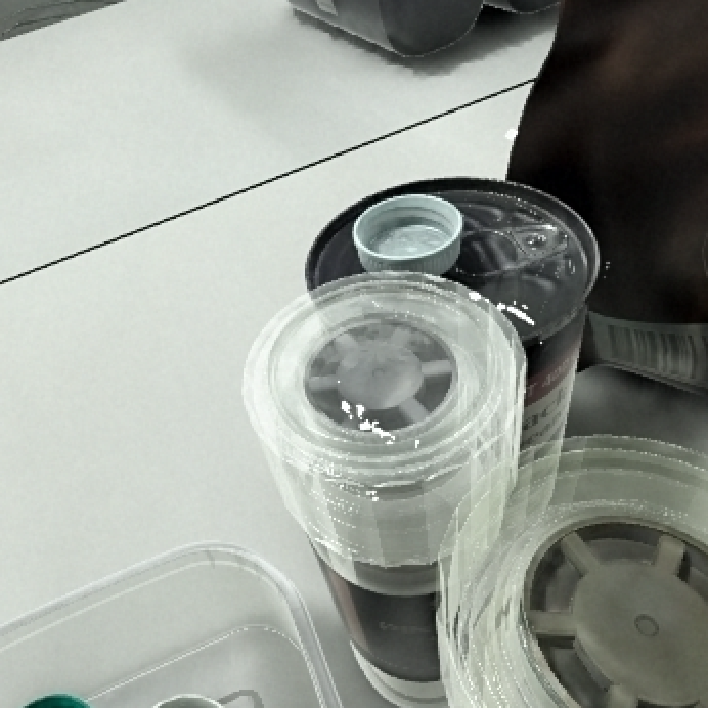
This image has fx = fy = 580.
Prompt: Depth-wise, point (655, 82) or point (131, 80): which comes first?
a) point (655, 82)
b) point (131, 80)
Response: a

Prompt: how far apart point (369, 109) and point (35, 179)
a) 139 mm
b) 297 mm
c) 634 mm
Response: b

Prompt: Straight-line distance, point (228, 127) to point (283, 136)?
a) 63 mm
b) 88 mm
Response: a

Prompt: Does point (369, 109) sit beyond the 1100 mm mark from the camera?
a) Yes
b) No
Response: b

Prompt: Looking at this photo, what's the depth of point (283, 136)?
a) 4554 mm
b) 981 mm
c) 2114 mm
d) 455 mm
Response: d

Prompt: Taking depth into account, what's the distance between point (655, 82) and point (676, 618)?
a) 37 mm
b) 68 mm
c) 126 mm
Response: c

